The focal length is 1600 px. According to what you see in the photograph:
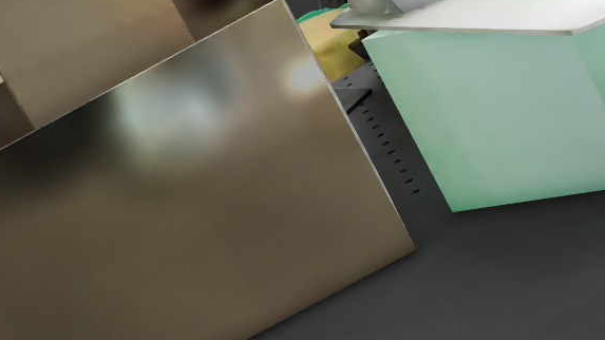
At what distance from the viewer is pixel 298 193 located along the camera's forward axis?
3.019ft

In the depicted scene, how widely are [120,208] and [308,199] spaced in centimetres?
10.8

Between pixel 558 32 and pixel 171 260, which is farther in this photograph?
pixel 171 260

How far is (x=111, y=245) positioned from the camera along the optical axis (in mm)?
919

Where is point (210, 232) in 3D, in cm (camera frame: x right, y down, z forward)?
(-5.3, 3.6, 92.2)

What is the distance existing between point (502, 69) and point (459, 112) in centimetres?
4.8

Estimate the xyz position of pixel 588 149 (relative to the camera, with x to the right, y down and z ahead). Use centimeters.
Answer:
(15.5, -1.1, 86.8)

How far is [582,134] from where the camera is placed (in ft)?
2.839

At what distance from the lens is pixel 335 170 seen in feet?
3.013

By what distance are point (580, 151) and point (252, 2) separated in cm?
32.6

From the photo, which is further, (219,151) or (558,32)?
(219,151)

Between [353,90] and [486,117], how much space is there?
1.355 feet

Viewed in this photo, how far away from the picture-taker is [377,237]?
93.1 centimetres

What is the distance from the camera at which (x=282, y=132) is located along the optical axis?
91.0 centimetres

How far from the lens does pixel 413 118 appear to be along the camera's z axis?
0.938m

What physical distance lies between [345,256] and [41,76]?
20.7 centimetres

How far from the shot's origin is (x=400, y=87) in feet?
3.051

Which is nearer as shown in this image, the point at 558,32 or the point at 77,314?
the point at 558,32

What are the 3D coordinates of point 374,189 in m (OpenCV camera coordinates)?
(0.041, 0.011, 0.923)

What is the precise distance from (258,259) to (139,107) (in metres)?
0.113

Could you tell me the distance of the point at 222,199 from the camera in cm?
91.8
